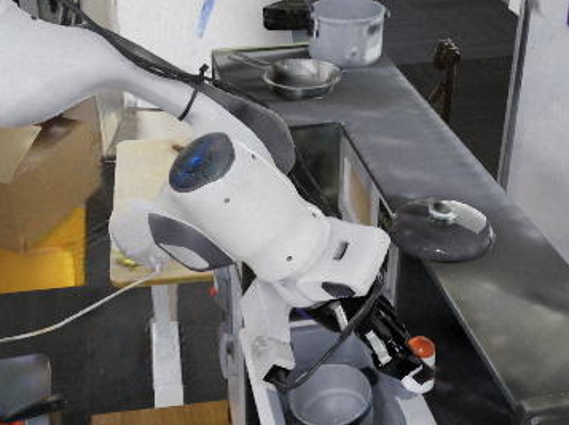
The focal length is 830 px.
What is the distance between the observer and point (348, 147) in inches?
46.40

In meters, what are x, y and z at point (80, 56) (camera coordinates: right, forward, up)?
(-0.191, 0.765, 0.146)

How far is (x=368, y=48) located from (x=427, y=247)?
1.797 feet

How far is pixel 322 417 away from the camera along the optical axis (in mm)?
1286

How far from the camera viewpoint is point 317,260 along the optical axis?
2.479 feet

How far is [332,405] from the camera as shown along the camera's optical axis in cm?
130.2

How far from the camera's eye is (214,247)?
0.77m

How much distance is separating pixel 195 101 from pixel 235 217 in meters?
0.16

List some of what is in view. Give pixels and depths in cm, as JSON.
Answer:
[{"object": "glass pot lid", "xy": [456, 230], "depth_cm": 91.9}, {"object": "grey pot", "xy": [338, 24], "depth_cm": 132.0}, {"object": "steel frying pan", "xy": [289, 83], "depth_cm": 131.0}]

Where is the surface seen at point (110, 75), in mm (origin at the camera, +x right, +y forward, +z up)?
(-167, 789, 132)

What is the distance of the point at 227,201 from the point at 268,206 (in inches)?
1.47

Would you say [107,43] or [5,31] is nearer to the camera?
[5,31]

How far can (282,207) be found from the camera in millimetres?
731

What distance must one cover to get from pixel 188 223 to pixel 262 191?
0.09m

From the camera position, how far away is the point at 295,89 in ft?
4.06

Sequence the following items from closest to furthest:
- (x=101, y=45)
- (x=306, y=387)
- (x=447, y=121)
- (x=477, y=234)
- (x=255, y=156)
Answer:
1. (x=255, y=156)
2. (x=101, y=45)
3. (x=477, y=234)
4. (x=306, y=387)
5. (x=447, y=121)

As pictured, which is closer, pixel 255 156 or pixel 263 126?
pixel 255 156

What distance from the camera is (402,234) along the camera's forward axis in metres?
0.92
